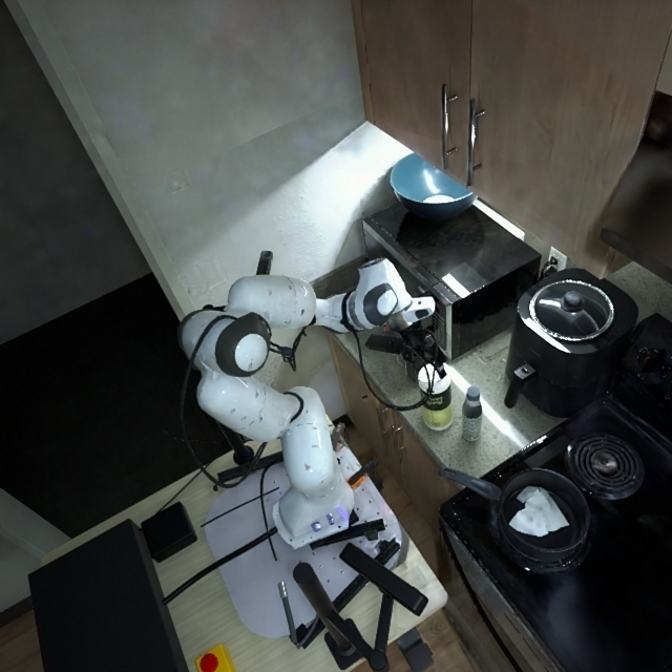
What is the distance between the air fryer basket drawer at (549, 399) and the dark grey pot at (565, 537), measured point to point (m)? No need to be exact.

0.4 meters

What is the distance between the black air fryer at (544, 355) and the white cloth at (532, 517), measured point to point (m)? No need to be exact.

0.4 meters

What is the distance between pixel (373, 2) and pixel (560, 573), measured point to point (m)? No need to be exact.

1.4 meters

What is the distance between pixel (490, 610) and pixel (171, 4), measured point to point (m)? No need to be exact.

1.6 meters

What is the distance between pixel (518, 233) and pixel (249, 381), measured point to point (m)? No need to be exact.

1.0 meters

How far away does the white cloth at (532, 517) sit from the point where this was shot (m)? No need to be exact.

About 1.3 meters from the camera.

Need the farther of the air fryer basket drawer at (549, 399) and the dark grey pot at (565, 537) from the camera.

The air fryer basket drawer is the more distant one.

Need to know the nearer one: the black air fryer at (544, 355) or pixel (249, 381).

Pixel (249, 381) sits closer.

